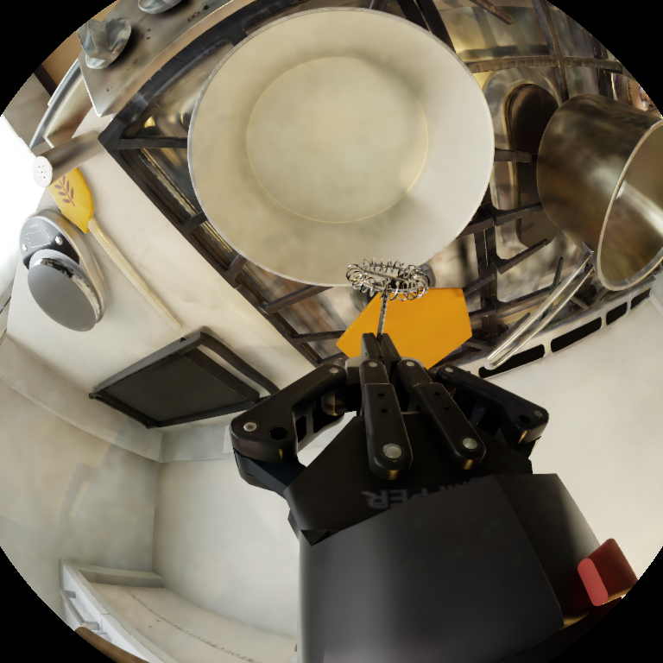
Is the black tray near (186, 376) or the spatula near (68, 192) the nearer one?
the spatula
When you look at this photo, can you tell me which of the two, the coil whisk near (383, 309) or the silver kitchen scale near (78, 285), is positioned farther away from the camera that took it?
the silver kitchen scale
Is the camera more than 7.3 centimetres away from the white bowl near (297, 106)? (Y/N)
Y
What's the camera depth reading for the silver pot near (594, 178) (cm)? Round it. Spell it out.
ten centimetres
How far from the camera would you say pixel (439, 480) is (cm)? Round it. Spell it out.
seven centimetres
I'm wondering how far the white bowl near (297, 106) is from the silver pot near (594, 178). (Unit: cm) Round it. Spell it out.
twenty-one centimetres
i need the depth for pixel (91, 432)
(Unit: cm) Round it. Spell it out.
fifty-four centimetres
